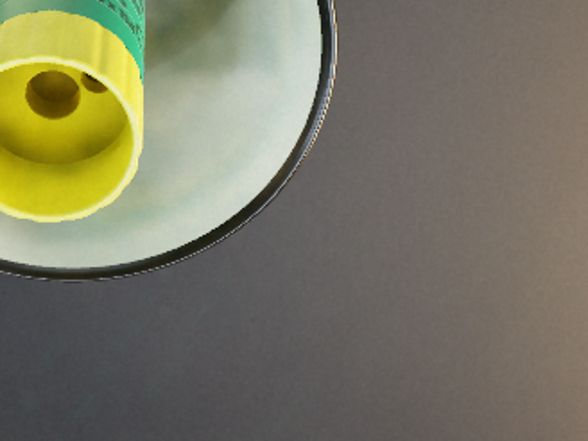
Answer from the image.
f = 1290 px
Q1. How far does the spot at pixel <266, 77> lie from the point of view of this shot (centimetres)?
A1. 25 centimetres

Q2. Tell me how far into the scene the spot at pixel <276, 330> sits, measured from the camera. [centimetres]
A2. 37 centimetres

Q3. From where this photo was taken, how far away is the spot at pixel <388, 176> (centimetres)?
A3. 35 centimetres

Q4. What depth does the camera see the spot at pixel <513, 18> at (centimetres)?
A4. 32 centimetres

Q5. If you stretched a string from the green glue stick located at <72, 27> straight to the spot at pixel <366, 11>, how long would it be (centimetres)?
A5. 14 centimetres

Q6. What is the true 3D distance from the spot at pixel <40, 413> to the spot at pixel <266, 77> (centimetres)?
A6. 17 centimetres

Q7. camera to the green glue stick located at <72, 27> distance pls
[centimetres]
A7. 20 centimetres

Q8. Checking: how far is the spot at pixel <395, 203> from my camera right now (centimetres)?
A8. 35 centimetres

